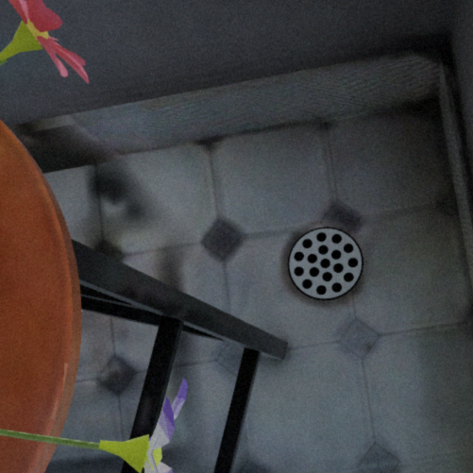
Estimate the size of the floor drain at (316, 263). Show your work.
True size ~ 8.3 cm
Edge pixels: (287, 263), (363, 263)
Size in pixels = 363 - 287 = 76 px
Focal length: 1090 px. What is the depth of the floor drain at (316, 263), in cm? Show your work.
Distance from the camera = focal length * true size / size in pixels = 1090 * 8.3 / 76 = 119.0 cm
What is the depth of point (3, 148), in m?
0.522
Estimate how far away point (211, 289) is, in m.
1.225
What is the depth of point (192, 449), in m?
1.191
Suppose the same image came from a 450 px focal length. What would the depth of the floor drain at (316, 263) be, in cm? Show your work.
Distance from the camera = focal length * true size / size in pixels = 450 * 8.3 / 76 = 49.1 cm
